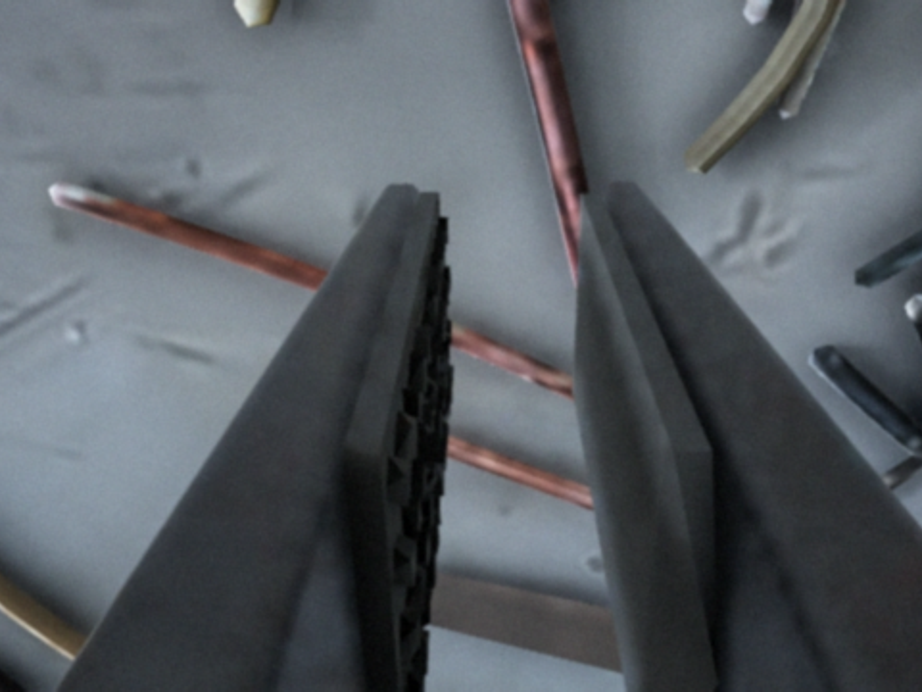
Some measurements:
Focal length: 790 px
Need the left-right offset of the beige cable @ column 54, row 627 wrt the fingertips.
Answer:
0.100 m to the left
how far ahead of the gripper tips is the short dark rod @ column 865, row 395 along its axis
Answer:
approx. 0.045 m
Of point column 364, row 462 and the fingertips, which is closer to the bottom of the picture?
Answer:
point column 364, row 462
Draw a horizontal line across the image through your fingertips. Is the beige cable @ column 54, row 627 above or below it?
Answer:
below
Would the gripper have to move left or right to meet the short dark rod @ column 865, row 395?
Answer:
right
